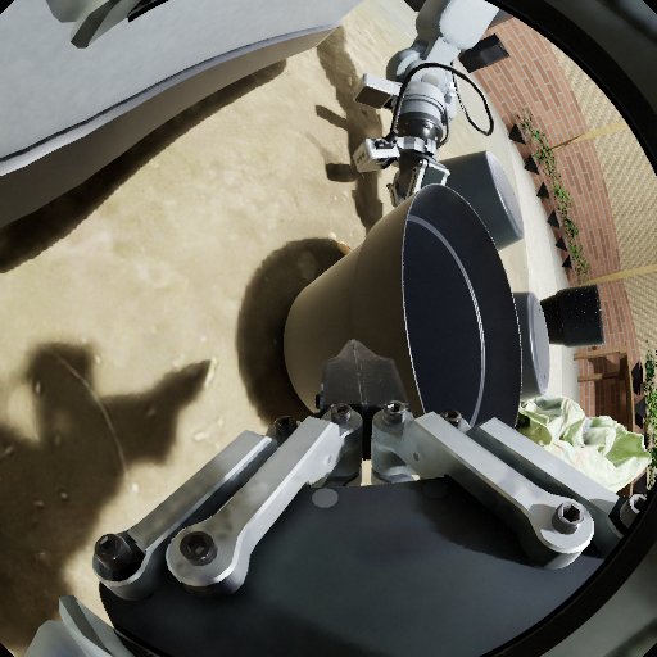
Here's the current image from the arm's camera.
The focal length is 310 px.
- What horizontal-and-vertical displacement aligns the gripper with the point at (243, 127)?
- 0.109 m left / 0.161 m up.
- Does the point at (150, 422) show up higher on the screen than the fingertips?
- No.
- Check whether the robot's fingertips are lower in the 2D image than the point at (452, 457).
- No.
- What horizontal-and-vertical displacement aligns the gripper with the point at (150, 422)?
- 0.141 m left / 0.077 m down.
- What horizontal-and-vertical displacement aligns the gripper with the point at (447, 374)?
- 0.115 m right / 0.105 m down.
